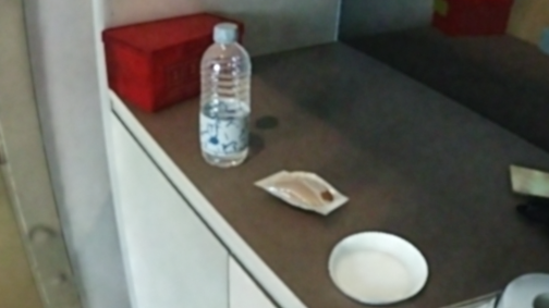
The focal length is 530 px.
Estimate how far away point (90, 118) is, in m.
0.992
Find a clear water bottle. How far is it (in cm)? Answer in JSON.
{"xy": [233, 110], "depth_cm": 67.6}
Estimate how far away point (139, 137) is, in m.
0.846
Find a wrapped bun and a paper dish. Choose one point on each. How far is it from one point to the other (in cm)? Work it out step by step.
Wrapped bun: pixel (303, 187), depth ≈ 61.9 cm
Paper dish: pixel (391, 266), depth ≈ 56.9 cm
Gap in the image plane ≈ 12.8 cm
Depth gap = 61.9 − 56.9 = 5.0 cm
Straight-line distance = √(gap in the image plane² + depth gap²) = √(12.8² + 5.0²) = 13.7 cm
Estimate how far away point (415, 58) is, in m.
1.016
